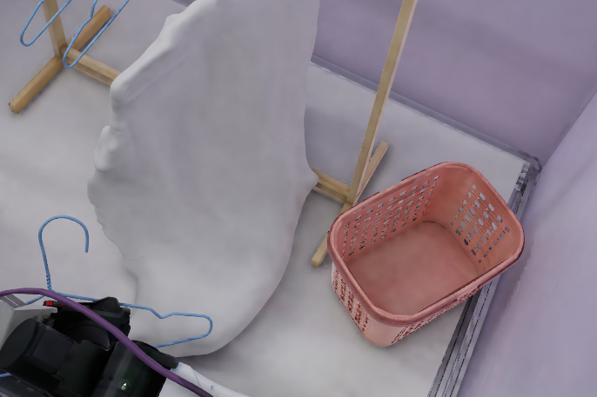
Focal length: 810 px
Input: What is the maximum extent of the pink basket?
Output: 12.1 inches
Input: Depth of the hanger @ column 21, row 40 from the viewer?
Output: 42.7 inches
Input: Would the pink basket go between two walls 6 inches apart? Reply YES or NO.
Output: NO
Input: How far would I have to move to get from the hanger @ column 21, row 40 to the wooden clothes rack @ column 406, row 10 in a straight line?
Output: 20.5 inches
